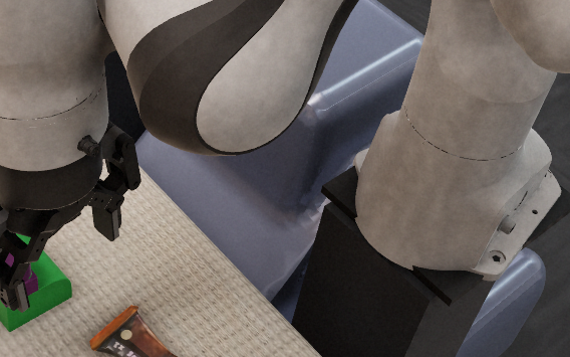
1. How far off is the spot at x=344, y=313 from the spot at x=335, y=90?
1. 24 cm
2. 15 cm
1
2. Need the camera-distance difference: the spot at x=299, y=315 minus the spot at x=213, y=14.
1. 223 cm
2. 62 cm
3. 118 cm
4. 421 cm
2
3. Give me the range from the camera to the spot at x=335, y=90.
1. 345 cm
2. 621 cm
3. 192 cm
4. 107 cm
4
4. Estimate how far from the lens the spot at x=87, y=131 is.
1. 511 cm
2. 250 cm
3. 60 cm
4. 123 cm
3
5. I'd like to know the distance between the spot at x=318, y=121 and the spot at x=213, y=14.
1. 29 cm
2. 15 cm
3. 7 cm
4. 58 cm
4
